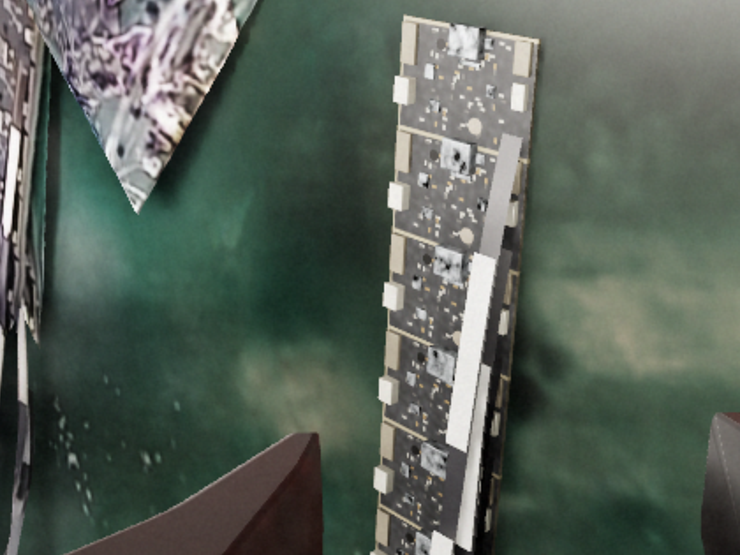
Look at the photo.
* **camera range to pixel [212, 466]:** 32 cm.
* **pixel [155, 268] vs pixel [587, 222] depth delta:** 11 cm.
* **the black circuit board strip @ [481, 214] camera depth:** 22 cm.
